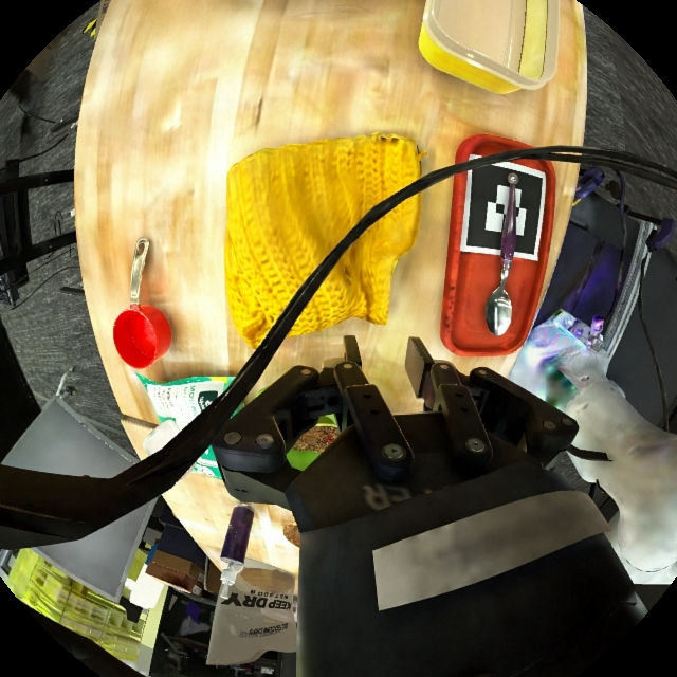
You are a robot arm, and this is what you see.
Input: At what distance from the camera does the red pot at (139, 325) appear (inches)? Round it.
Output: 12 in
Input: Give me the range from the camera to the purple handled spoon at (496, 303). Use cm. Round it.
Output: 28 cm
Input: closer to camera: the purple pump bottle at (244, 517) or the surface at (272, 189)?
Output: The surface at (272, 189)
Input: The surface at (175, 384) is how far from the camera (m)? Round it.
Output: 0.32 m
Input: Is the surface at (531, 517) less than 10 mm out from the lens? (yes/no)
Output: No
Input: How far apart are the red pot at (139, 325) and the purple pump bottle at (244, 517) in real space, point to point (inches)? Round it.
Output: 17 in
